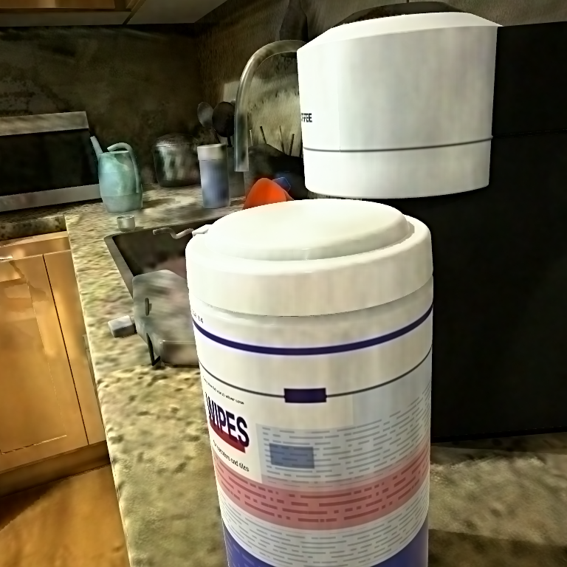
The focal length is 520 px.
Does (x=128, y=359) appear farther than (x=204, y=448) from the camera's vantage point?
Yes

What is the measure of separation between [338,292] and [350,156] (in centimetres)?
17.0

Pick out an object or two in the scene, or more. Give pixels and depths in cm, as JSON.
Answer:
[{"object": "watering can", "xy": [122, 176], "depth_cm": 146.0}, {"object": "light grey block", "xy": [126, 323], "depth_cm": 66.0}]

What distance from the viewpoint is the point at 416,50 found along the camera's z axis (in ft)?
0.96

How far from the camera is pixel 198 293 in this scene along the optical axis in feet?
0.67

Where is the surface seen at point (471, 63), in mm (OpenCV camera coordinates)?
(109, -128, 300)

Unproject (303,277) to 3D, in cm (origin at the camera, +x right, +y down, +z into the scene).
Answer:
(0.7, -0.2, 17.7)

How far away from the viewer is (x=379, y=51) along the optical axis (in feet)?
0.97

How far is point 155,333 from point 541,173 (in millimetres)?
413

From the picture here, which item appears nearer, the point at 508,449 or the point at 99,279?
the point at 508,449

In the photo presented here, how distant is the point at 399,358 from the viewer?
197 mm

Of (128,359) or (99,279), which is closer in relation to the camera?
(128,359)

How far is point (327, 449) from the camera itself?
19.9 cm

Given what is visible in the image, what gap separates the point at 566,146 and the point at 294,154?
42.85 inches

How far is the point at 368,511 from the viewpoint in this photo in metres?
0.21

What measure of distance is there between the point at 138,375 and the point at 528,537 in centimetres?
39.0

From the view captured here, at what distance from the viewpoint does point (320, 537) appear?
0.700 ft

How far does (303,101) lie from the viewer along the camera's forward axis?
353 millimetres
